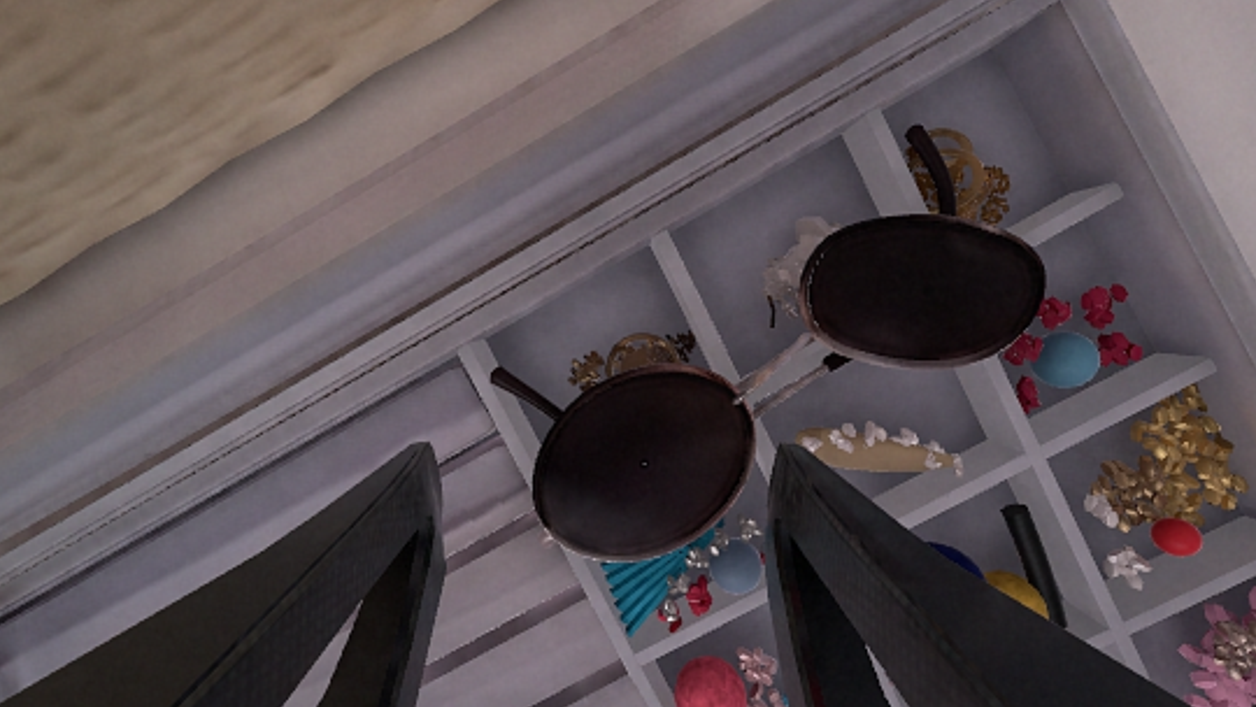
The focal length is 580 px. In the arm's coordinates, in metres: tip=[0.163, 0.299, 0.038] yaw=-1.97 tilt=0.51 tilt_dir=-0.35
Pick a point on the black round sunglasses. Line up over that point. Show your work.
Black round sunglasses: at (612, 429)
Where the gripper would land: (605, 441)
Error right in the picture ≈ 0.001 m
Error up in the picture ≈ 0.003 m
Picture right, in the arm's axes = (cos(yaw), sin(yaw)) = (cos(-1.97), sin(-1.97)) = (-0.389, -0.921)
Picture up, in the arm's axes = (-sin(yaw), cos(yaw)) = (0.921, -0.389)
Move = error right * picture right + error up * picture up = 0.001 * (-0.389, -0.921) + 0.003 * (0.921, -0.389) = (0.002, -0.002) m
Target = tip + move = (0.163, 0.299) + (0.002, -0.002) = (0.165, 0.297) m
Distance to move = sqrt(0.002^2 + (-0.002)^2) = 0.003 m
Already lined up (within 0.02 m)? 0.003 < 0.02, so yes
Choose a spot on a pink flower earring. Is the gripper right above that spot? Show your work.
Pink flower earring: at (1229, 652)
Where the gripper would land: (605, 441)
Error right in the picture ≈ 0.150 m
Error up in the picture ≈ -0.056 m
Picture right, in the arm's axes = (cos(yaw), sin(yaw)) = (cos(-1.97), sin(-1.97)) = (-0.389, -0.921)
Picture up, in the arm's axes = (-sin(yaw), cos(yaw)) = (0.921, -0.389)
Move = error right * picture right + error up * picture up = 0.150 * (-0.389, -0.921) + (-0.056) * (0.921, -0.389) = (-0.110, -0.116) m
Target = tip + move = (0.163, 0.299) + (-0.110, -0.116) = (0.053, 0.183) m
Distance to move = sqrt((-0.110)^2 + (-0.116)^2) = 0.160 m
Lined up (within 0.02 m)? 0.160 >= 0.02, so no
